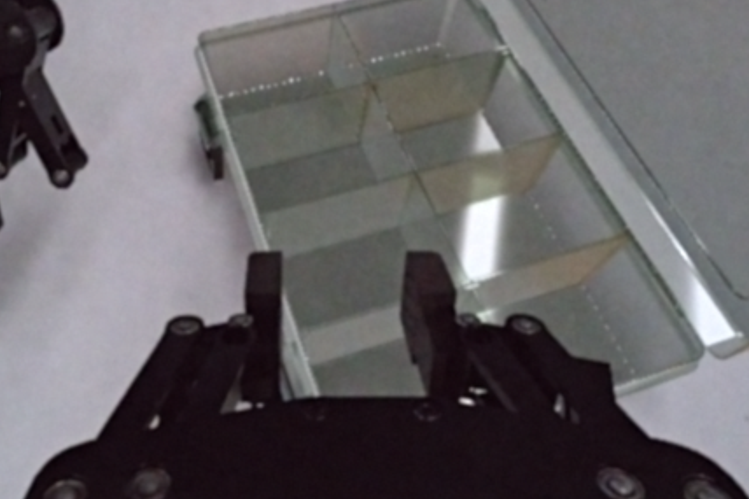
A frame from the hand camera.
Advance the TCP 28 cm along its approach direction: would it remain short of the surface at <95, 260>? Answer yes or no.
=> No.
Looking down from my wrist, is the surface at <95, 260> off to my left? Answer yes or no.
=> Yes.
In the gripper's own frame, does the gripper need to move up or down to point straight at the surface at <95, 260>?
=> Down.
